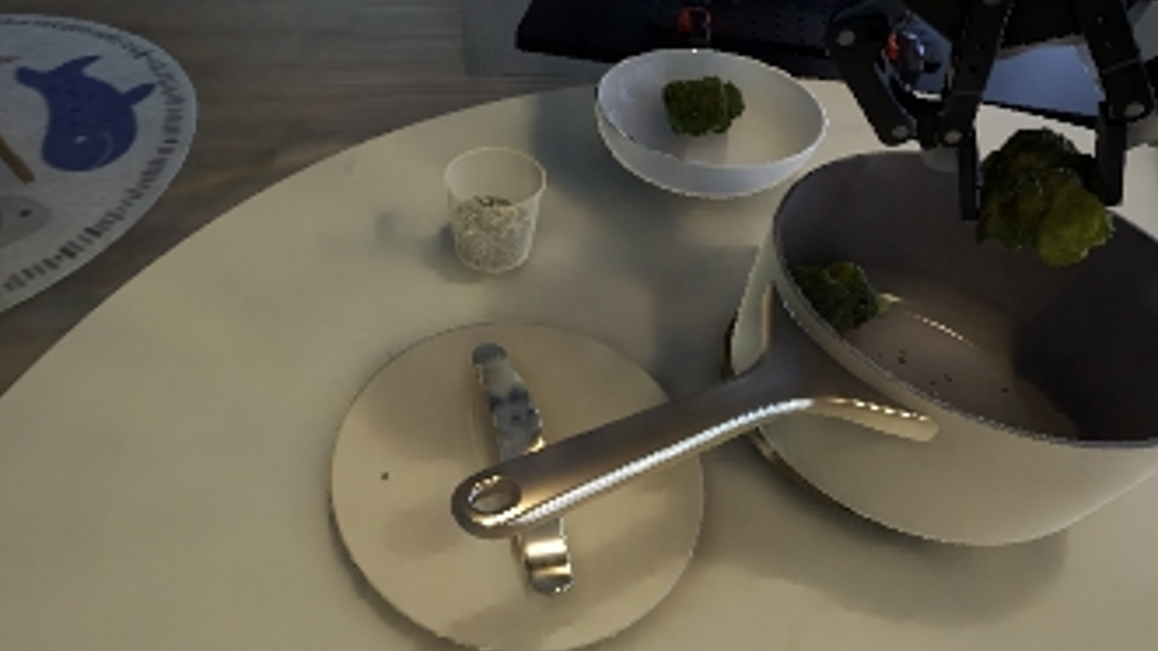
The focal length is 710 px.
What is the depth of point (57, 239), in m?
1.629
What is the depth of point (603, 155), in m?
0.612
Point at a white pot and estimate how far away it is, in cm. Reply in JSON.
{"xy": [1033, 449], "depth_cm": 27.9}
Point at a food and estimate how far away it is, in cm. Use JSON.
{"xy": [683, 103], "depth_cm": 58.5}
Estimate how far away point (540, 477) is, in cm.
24.8
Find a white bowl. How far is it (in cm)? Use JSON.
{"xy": [697, 166], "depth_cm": 51.0}
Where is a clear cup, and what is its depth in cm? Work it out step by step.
Pixel: (512, 169)
Edges: (495, 147), (495, 273)
Size in the image = 273 - 147 = 126 px
True size ≈ 9.0 cm
Depth = focal length · true size / size in the image = 710 · 9.0 / 126 = 50.7 cm
